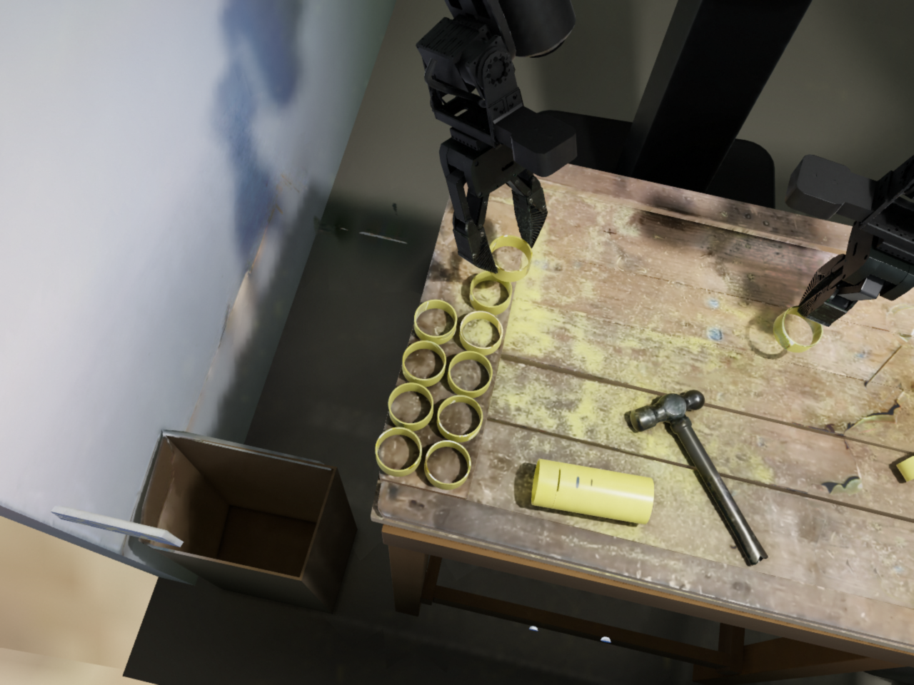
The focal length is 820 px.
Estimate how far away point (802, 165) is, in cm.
77.9
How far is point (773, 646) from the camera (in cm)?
134.5
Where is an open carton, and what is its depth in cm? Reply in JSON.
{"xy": [262, 548], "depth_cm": 176.3}
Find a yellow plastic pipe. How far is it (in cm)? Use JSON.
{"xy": [575, 492], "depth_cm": 88.5}
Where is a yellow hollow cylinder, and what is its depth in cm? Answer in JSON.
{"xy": [541, 483], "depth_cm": 88.6}
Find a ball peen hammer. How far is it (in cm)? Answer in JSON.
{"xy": [657, 412], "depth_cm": 95.5}
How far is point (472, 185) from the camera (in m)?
0.840
